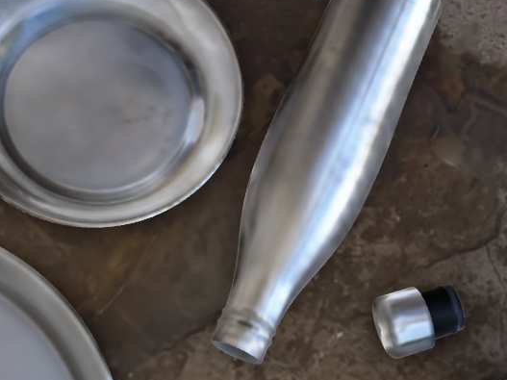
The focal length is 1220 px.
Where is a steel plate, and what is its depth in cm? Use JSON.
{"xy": [78, 127], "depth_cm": 75.0}
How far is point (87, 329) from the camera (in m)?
0.691
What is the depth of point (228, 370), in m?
0.708
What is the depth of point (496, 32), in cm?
78.2
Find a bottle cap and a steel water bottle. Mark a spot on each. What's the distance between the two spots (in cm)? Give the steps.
Bottle cap: pixel (406, 330), depth ≈ 68.4 cm
Steel water bottle: pixel (358, 98), depth ≈ 69.1 cm
Gap across the image ≈ 13.3 cm
Depth gap = 69.1 - 68.4 = 0.7 cm
Distance = √(gap across the image² + depth gap²) = √(13.3² + 0.7²) = 13.3 cm
